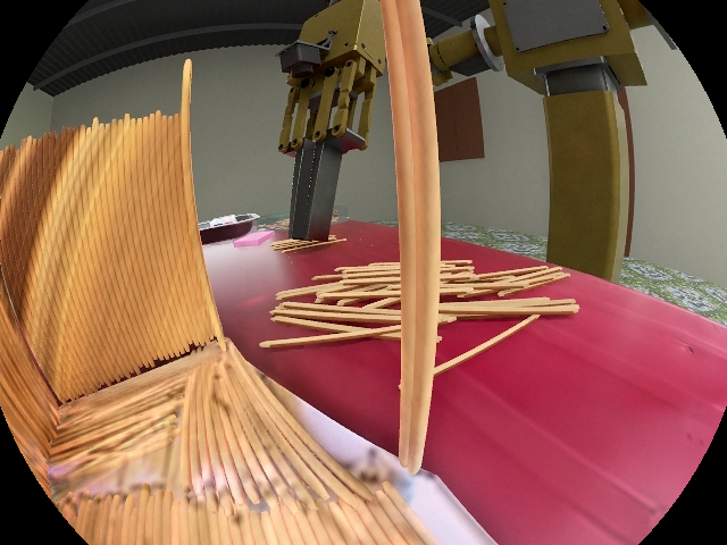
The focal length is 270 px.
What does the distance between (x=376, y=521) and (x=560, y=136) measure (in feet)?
1.949

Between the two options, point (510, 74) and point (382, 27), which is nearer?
point (382, 27)

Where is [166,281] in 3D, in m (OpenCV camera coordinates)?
(-0.048, 0.002, 0.053)

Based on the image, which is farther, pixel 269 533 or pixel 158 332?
pixel 158 332

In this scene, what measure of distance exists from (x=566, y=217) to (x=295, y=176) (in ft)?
1.647

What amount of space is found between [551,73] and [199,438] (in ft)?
2.176

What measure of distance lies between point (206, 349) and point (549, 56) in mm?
660

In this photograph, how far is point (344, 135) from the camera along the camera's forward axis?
0.542ft

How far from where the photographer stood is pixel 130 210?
43mm

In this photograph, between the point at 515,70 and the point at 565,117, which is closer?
the point at 565,117

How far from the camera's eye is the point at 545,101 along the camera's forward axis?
14.55 inches

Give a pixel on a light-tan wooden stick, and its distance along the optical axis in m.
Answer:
(332, 329), 0.081 m

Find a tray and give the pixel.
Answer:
[207, 233]

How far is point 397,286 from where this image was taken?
10.1 centimetres

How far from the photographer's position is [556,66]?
0.310 meters

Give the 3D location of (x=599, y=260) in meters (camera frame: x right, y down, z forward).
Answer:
(0.439, -0.022, 0.360)

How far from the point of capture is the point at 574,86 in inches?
12.02

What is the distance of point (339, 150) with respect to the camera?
0.189m

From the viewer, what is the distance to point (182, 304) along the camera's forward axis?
0.057 meters
